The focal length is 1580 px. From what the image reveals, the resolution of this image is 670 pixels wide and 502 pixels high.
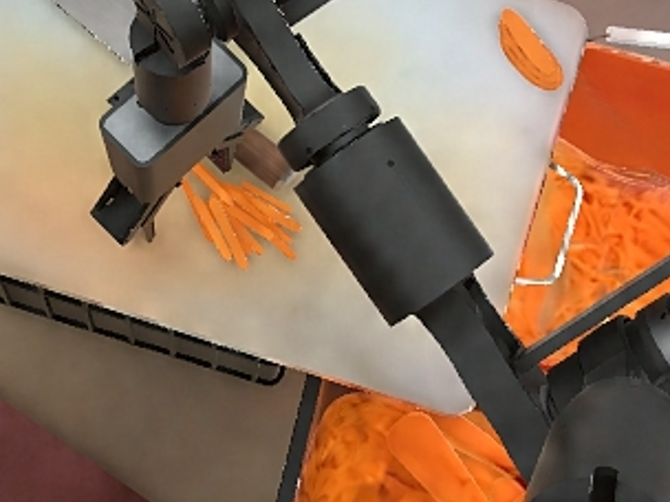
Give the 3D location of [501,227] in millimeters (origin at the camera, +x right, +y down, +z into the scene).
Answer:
(132, -18, 1246)

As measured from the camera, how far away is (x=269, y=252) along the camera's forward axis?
1228mm

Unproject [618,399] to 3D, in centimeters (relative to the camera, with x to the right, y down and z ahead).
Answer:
(13.1, 6.9, 72.4)

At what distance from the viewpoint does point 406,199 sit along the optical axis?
84.8cm

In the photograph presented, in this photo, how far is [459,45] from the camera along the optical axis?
4.209 ft

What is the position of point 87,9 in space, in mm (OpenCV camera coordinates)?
(-193, -189, 1260)

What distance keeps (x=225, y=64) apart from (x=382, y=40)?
0.28 metres

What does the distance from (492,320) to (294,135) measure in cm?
15.4

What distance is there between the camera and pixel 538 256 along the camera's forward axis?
149.2 centimetres

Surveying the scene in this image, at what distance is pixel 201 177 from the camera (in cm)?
123.1

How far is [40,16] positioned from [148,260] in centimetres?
21.5

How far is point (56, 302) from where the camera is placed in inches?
62.97

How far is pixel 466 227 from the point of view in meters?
0.86

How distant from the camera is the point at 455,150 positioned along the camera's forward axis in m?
1.26

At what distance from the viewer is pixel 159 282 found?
1.22m

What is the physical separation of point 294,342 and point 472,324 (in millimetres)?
368
